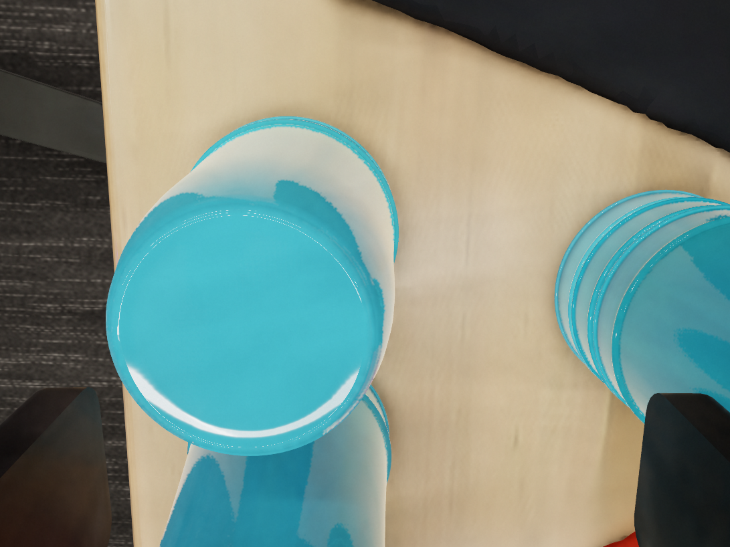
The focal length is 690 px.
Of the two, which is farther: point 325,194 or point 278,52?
point 278,52

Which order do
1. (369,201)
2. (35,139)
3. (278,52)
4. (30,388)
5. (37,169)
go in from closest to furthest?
(369,201) → (278,52) → (35,139) → (37,169) → (30,388)

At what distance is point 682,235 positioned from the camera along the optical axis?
7.61 inches

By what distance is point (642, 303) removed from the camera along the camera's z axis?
190 mm

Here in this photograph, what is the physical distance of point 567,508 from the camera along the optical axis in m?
0.273

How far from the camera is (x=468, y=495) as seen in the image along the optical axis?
0.270m

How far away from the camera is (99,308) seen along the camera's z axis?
128.8cm

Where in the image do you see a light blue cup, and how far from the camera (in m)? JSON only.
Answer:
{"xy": [306, 308], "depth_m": 0.128}

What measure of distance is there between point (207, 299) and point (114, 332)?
1.8cm

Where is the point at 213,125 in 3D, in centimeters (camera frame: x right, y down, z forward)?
(-5.1, -5.0, 23.4)

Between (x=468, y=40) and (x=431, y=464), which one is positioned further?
(x=431, y=464)

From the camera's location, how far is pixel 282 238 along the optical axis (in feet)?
0.407

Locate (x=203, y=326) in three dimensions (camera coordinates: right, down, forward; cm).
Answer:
(-3.0, 1.0, 12.8)

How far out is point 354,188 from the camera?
163mm

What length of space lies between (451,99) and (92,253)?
3.782 ft

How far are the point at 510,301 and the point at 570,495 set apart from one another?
85 millimetres

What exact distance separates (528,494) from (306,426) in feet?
0.550

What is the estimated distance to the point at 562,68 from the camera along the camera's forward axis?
0.225 meters
